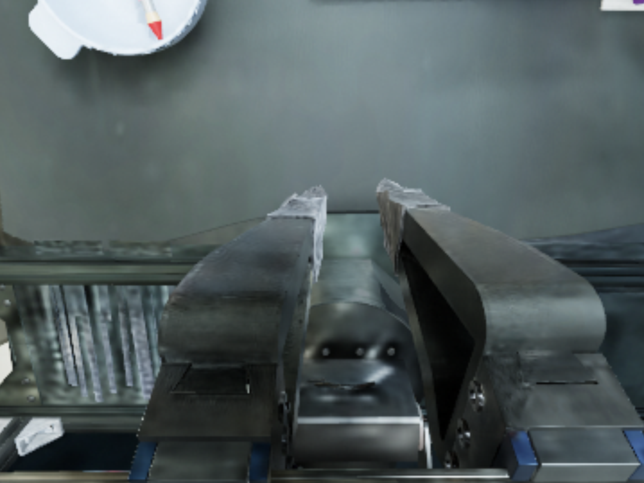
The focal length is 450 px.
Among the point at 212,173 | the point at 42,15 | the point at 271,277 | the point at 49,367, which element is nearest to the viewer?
the point at 271,277

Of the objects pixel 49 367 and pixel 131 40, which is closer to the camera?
pixel 131 40

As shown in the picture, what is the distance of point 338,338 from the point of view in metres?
0.32

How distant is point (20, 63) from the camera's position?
35.6cm

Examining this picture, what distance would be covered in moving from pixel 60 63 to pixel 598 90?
1.450 ft

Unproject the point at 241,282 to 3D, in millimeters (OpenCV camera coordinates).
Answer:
(-14, 7, 80)

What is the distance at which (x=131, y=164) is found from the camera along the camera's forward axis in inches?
15.22

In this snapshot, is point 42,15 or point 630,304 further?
point 630,304

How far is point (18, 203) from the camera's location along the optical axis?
40.1 cm

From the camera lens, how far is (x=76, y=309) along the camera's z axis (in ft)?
1.45

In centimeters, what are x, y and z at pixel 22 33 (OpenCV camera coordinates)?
(-23.9, -16.7, 34.7)

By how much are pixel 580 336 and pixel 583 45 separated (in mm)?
366

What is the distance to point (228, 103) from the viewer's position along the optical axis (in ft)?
1.20

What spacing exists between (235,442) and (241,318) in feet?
0.06

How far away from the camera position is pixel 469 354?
108mm

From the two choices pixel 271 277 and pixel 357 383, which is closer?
pixel 271 277

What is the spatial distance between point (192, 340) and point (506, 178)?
1.221 feet

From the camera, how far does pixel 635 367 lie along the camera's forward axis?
1.522ft

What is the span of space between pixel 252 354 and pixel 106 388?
47.5 cm

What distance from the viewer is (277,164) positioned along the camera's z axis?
1.266 ft

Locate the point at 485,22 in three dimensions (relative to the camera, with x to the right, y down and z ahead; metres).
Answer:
(0.129, -0.174, 0.341)

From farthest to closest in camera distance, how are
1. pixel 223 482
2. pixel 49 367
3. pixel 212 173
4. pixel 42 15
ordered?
pixel 49 367, pixel 212 173, pixel 42 15, pixel 223 482

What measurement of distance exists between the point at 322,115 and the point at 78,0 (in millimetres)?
200
